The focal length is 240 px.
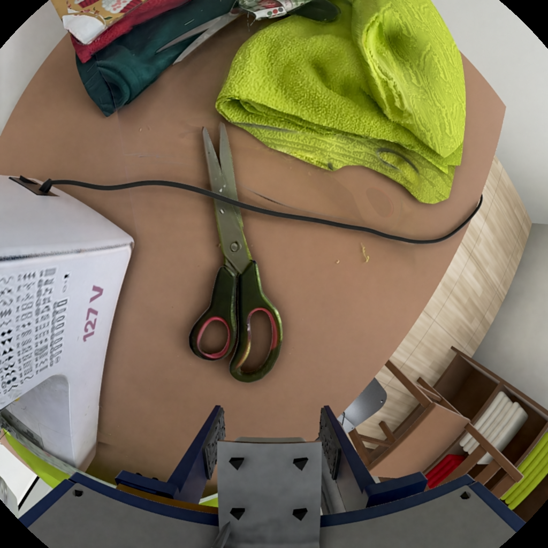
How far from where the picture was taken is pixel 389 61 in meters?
0.151

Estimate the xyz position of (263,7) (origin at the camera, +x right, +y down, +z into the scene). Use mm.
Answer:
(-10, -251, 130)

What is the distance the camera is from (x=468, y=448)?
2.353ft

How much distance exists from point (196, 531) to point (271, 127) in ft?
0.837

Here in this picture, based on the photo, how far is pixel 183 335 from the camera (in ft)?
0.730

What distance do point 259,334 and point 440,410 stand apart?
0.924 metres

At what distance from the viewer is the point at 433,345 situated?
3.850 ft

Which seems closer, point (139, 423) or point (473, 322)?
point (139, 423)

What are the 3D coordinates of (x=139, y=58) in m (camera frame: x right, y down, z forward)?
(-0.136, -0.218, 0.151)

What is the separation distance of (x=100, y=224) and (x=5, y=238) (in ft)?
0.340

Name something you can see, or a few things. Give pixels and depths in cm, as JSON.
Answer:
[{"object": "scissors", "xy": [210, 31], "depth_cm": 15.0}, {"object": "folded lime green cloth", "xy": [326, 109], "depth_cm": 17.4}, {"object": "wooden chair", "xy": [425, 447], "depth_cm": 73.0}, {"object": "black power cord", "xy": [46, 189], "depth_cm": 14.0}]

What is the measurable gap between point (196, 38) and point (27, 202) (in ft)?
0.736

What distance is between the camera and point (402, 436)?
2.329 ft

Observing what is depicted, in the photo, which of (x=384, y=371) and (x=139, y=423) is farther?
(x=384, y=371)

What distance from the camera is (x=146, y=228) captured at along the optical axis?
0.659ft

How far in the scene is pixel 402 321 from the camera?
0.798 ft

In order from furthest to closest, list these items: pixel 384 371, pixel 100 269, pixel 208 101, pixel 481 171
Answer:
pixel 384 371 > pixel 481 171 > pixel 208 101 > pixel 100 269

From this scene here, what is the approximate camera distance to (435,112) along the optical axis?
15.9 cm
